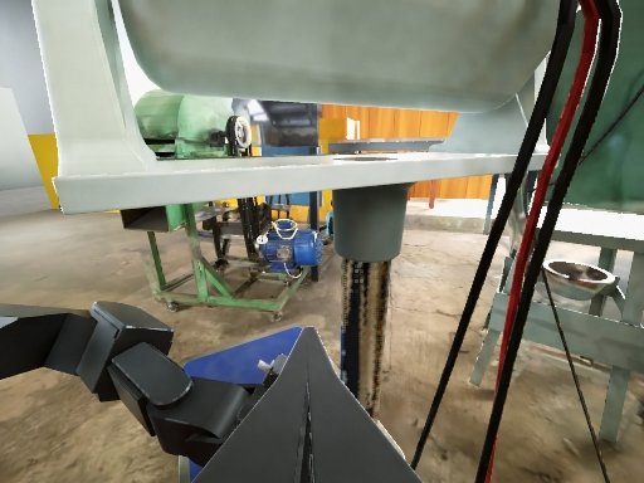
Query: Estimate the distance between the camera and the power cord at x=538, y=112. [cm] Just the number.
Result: 12.6
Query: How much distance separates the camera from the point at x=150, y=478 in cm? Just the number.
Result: 68.0
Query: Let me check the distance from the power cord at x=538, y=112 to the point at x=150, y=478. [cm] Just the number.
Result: 100.4
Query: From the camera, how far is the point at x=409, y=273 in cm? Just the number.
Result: 176.0
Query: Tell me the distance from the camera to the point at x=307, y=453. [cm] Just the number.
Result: 7.9
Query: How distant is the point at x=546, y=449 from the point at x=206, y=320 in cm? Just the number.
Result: 130.0
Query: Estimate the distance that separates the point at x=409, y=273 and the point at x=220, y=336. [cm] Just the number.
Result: 117.4
